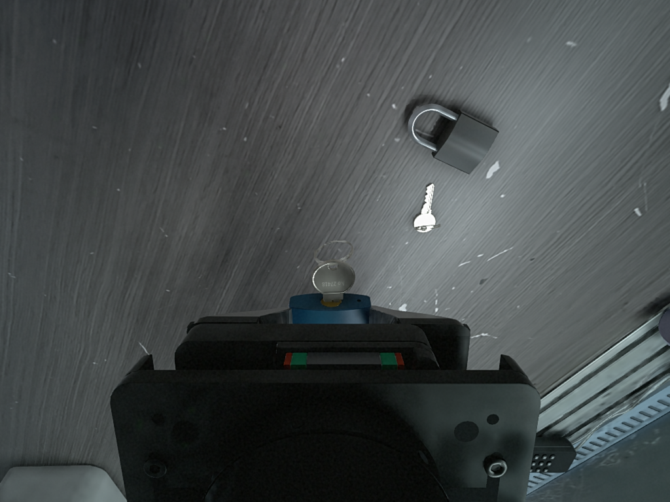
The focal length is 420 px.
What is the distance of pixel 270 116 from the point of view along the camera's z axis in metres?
0.262

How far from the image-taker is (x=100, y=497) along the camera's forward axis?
0.503 m

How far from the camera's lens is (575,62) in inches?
9.53

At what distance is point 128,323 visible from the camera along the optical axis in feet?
1.212

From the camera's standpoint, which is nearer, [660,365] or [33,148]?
[33,148]

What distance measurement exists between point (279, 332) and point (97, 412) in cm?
43.6

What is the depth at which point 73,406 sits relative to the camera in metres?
0.442

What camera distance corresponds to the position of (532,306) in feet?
1.164

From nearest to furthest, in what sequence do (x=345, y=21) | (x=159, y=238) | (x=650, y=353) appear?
(x=345, y=21) → (x=159, y=238) → (x=650, y=353)

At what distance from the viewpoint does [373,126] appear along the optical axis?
0.265m

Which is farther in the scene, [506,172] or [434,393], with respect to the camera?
[506,172]

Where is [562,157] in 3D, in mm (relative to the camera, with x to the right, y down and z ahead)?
(151, -62, 276)

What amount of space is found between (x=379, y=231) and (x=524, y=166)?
0.355ft

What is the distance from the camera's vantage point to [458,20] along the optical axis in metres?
0.230

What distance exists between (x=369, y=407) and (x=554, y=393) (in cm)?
40.2

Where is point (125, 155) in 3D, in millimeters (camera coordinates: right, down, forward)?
(-139, -63, 278)

